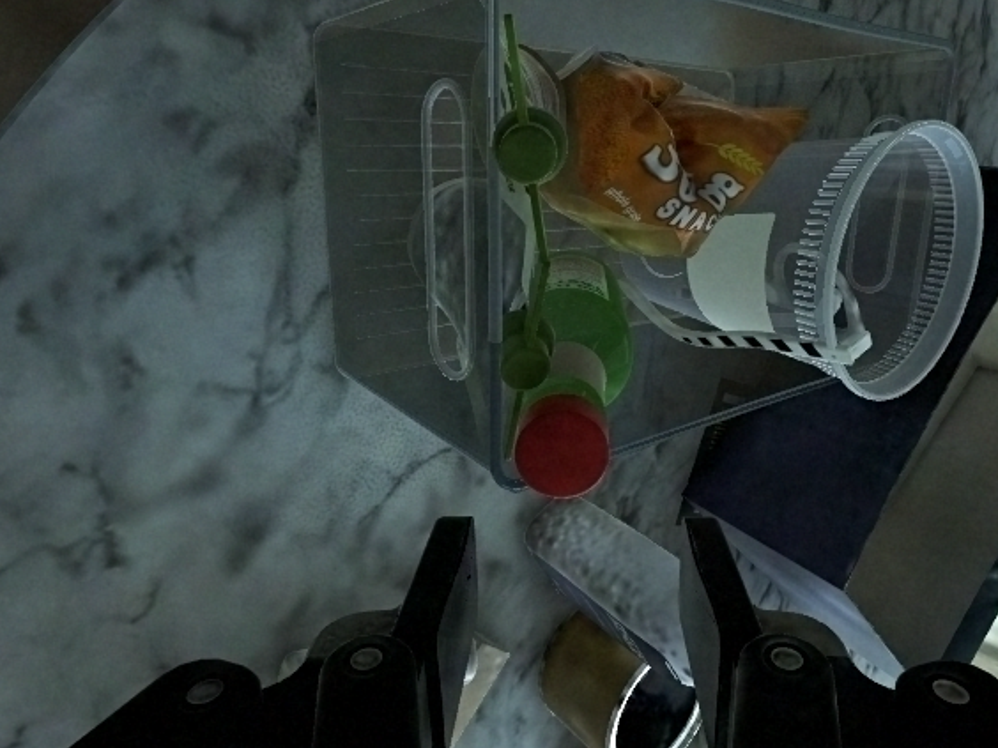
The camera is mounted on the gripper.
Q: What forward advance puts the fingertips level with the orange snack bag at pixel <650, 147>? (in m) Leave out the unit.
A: 0.171
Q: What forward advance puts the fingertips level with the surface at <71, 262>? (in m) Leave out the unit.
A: 0.114
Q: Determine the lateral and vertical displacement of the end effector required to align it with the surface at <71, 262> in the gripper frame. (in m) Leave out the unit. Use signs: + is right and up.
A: [-0.167, 0.040]
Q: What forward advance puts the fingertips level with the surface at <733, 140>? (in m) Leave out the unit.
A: 0.199
